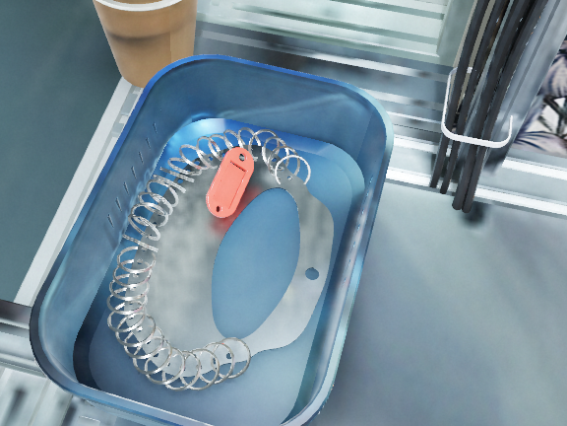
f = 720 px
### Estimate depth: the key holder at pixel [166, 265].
44.8 cm

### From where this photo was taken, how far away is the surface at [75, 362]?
41.0 cm

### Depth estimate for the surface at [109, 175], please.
41.9 cm

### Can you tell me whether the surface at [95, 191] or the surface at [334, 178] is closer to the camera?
the surface at [95, 191]

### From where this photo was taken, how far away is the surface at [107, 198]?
42.1 cm

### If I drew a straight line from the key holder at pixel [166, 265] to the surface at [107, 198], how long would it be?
5.9 cm

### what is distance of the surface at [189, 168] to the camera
49.0 cm

